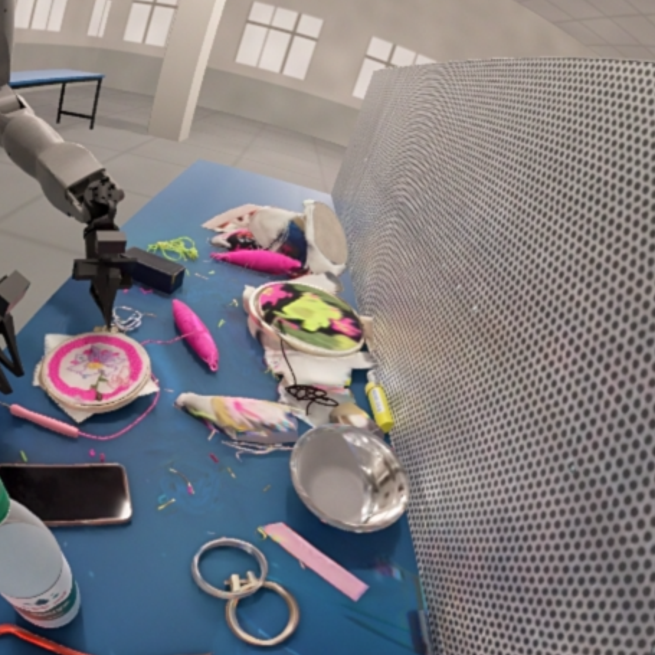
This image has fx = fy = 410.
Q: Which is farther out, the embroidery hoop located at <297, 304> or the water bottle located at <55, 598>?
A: embroidery hoop
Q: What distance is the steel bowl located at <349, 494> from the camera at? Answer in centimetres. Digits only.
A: 52.9
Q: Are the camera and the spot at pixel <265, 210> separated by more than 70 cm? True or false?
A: True.
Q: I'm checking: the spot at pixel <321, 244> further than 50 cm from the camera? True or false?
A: True.
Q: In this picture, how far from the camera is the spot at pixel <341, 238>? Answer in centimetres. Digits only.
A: 116.0
